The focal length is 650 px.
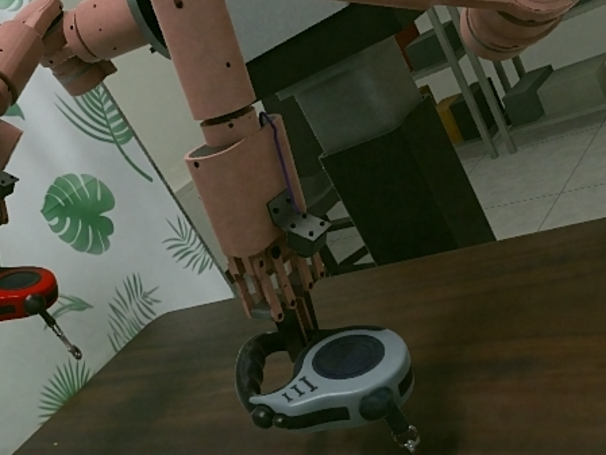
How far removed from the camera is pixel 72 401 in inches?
40.21

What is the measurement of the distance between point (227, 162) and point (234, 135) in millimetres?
24

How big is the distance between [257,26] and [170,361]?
0.489 metres

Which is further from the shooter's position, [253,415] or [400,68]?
[400,68]

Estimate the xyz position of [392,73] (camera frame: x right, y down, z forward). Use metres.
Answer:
(0.120, -0.207, 0.899)

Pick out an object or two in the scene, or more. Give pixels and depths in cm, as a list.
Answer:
- grey retractable leash housing (377, 362): 47.6 cm
- red retractable leash housing (18, 289): 68.4 cm

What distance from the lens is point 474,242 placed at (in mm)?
959

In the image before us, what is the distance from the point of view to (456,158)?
3.188 ft

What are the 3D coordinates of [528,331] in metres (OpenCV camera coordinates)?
(0.203, 0.094, 0.586)

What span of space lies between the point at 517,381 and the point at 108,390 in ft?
2.185

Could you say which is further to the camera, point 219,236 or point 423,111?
point 423,111

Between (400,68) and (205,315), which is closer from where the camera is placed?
(400,68)

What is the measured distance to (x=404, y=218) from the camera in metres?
0.922

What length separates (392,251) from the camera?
96.3 cm

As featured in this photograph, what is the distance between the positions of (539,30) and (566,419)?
0.940 ft

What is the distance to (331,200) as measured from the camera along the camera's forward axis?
7.870ft

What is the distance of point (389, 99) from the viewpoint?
879 millimetres

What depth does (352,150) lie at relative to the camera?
35.65 inches
